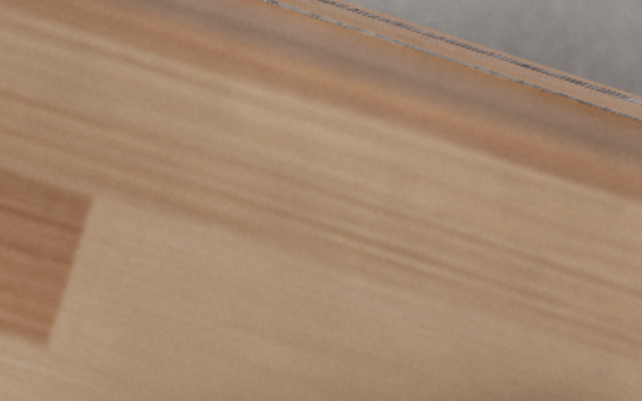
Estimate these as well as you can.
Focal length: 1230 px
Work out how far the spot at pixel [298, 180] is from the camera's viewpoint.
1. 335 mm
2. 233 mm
2
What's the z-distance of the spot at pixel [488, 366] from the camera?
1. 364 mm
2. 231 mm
2
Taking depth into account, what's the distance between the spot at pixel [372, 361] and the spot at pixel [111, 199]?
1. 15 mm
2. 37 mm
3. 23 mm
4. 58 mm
4
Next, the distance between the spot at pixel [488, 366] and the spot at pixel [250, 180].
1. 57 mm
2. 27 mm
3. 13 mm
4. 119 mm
1
